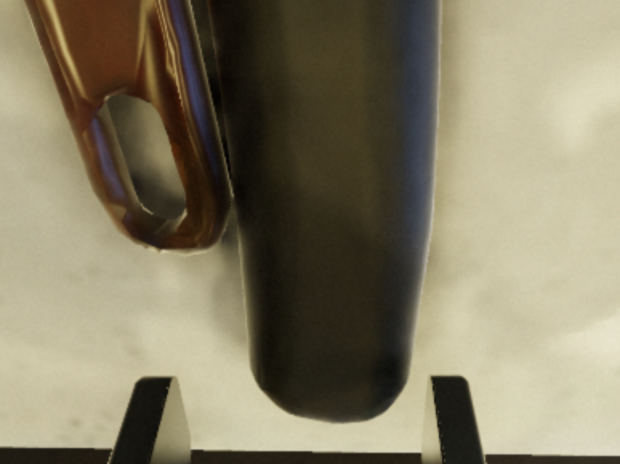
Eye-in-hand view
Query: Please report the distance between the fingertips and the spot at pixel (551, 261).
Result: 5.1 centimeters.
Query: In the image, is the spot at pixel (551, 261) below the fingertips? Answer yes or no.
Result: No.
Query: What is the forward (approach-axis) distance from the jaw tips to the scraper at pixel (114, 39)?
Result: 0.5 centimeters.
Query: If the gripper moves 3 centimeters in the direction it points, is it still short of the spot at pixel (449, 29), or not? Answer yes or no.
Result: No.
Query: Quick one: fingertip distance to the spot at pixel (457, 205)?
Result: 4.5 centimeters.
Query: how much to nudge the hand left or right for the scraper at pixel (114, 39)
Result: 2.3 centimeters to the left.
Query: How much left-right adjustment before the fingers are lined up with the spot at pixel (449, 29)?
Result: 2.1 centimeters to the right.
